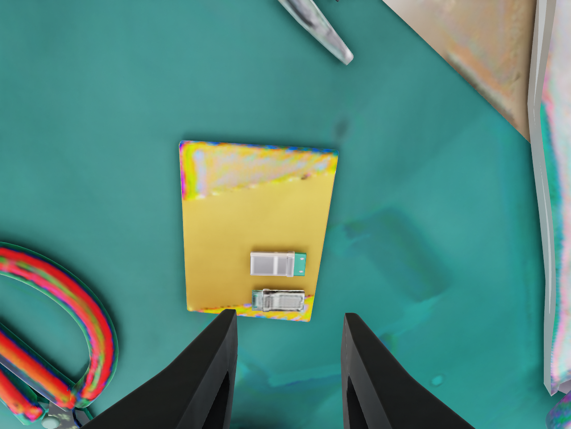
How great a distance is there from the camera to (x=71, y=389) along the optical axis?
0.552ft

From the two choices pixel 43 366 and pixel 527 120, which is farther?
pixel 43 366

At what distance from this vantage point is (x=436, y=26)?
10.6cm

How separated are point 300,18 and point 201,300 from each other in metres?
0.090

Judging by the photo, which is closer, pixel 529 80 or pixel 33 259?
pixel 529 80

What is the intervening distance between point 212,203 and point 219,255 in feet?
0.060

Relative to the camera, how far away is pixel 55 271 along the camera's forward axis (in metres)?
0.137

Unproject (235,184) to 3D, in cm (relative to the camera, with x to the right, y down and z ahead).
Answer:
(-1.4, -0.8, 12.6)

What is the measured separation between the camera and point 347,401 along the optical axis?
102mm

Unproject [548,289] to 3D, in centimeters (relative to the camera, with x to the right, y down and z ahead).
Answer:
(8.3, 2.4, 14.6)

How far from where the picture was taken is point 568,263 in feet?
0.435

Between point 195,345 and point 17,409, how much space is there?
120mm

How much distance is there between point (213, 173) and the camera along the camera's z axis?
0.124m

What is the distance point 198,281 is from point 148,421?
0.081 m

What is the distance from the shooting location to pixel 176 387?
0.241ft

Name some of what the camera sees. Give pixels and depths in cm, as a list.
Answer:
- red handled scissors (96, 319): 14.6 cm
- loose terminal (267, 299): 14.5 cm
- small silver terminal (284, 266): 13.8 cm

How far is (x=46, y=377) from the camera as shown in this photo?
6.36 inches
